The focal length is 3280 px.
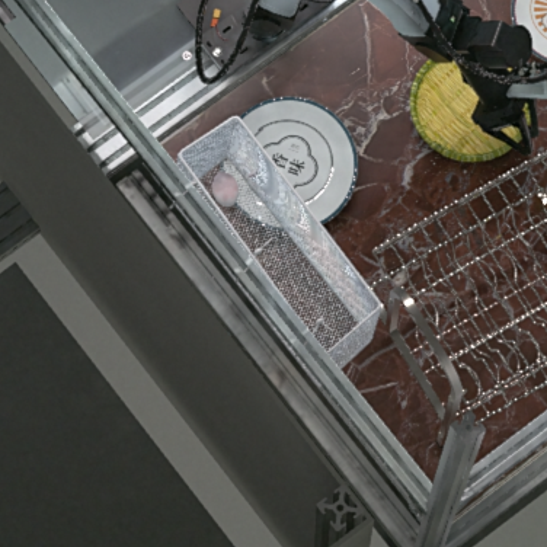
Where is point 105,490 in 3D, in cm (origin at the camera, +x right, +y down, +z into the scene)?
(-24.2, 31.3, 470.5)

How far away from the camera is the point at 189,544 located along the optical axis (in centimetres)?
468.6

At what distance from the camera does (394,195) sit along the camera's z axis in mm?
4813

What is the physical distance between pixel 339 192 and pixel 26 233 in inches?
18.17

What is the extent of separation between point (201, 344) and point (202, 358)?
0.271ft

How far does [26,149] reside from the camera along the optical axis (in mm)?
4338

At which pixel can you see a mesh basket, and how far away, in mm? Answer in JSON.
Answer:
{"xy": [261, 170], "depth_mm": 4519}

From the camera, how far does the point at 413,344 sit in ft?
15.611

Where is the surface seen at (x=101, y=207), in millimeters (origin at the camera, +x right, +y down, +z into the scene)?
(-213, -82, 4059)

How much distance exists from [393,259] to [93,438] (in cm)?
51.0

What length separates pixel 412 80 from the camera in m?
4.856

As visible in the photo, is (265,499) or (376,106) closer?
(265,499)

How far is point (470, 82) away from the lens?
4681 mm

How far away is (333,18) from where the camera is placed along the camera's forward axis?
4.879 meters

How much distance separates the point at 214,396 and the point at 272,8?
67.7 centimetres

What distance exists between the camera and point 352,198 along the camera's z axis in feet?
15.788
